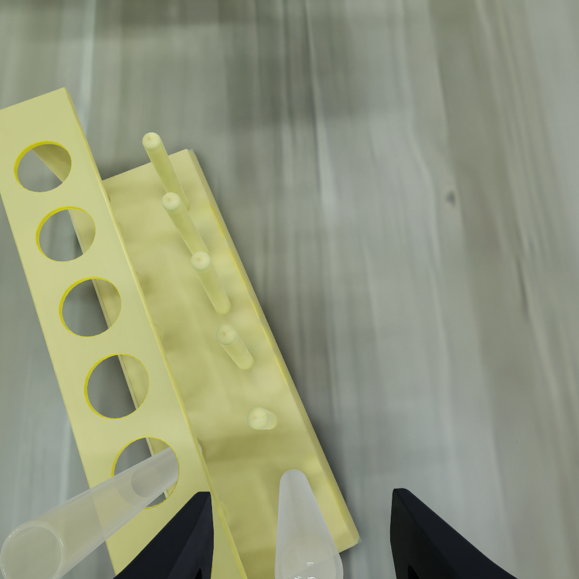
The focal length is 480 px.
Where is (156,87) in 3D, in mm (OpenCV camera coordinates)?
(-85, -128, 306)

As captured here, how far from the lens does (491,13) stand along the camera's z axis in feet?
1.053

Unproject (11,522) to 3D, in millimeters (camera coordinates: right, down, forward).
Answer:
(-138, 116, 240)

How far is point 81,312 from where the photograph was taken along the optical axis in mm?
268

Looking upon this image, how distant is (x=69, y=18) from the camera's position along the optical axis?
32.1cm

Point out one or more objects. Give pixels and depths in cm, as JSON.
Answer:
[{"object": "clear test tube", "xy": [88, 514], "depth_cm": 11.2}, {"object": "translucent test tube", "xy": [312, 560], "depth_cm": 9.1}]

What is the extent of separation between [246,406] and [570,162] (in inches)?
9.44

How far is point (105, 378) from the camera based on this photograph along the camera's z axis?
0.847 ft

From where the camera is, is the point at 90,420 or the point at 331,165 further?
the point at 331,165

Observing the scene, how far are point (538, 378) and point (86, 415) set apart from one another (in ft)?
0.730

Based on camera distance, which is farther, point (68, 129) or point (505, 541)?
point (505, 541)

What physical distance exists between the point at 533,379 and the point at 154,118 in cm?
26.8

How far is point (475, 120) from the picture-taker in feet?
0.983

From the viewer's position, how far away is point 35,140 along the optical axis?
198 millimetres

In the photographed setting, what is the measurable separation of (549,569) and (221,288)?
0.208 metres

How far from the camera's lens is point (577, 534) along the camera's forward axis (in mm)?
238

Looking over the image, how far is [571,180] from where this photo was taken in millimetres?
289
